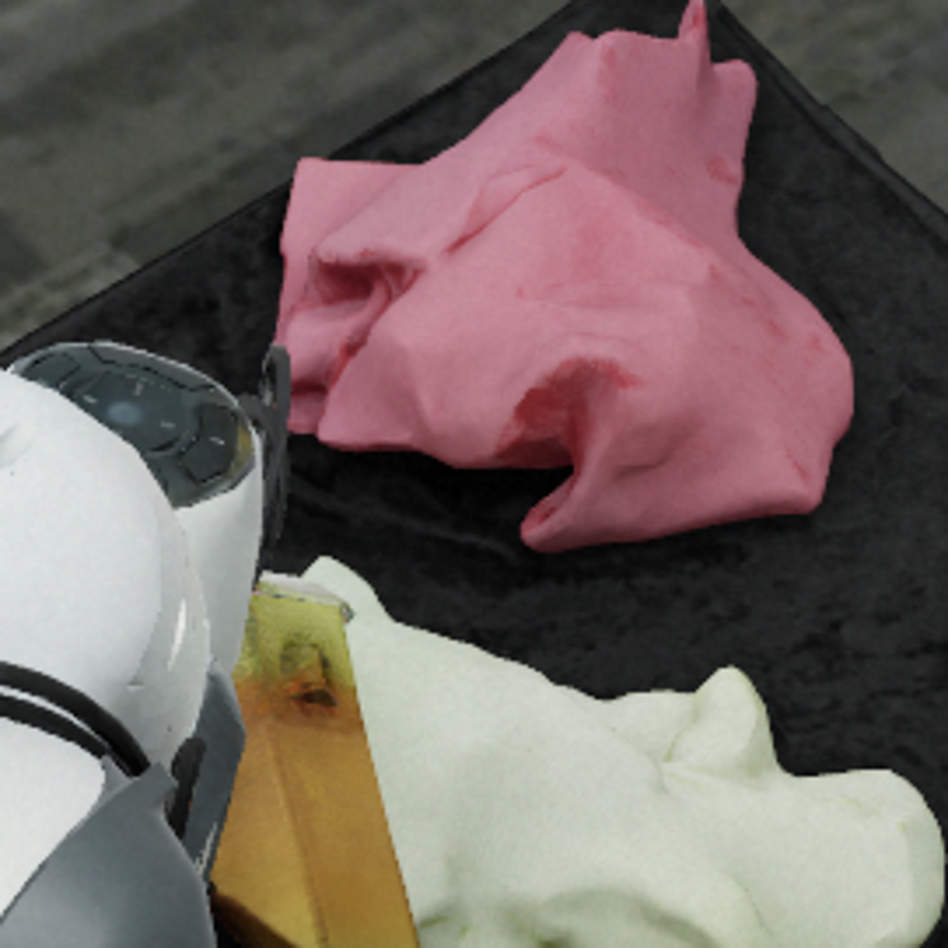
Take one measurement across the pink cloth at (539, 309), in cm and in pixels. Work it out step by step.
True size ≈ 14.4 cm
Endpoints: (479, 126), (617, 541)
Size in the image = √((617 - 479)² + (541 - 126)²) = 437 px
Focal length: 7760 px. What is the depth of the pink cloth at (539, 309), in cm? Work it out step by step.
Depth = focal length × true size / size in the image = 7760 × 14.4 / 437 = 255.7 cm
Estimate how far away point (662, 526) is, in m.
2.45
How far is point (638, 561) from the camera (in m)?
2.46
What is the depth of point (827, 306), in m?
2.52
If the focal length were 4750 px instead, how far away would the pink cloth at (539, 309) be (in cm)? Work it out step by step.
Depth = focal length × true size / size in the image = 4750 × 14.4 / 437 = 156.5 cm
